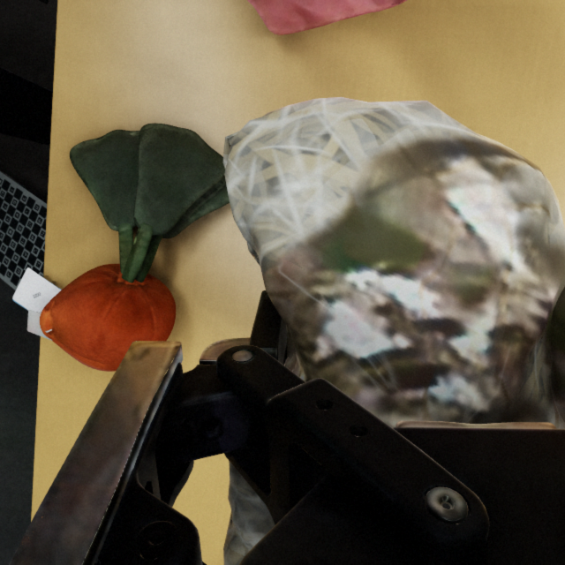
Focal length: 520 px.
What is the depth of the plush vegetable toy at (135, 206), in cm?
37.1
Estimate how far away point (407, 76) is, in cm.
39.6
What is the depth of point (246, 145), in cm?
14.0
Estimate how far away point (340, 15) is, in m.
0.330
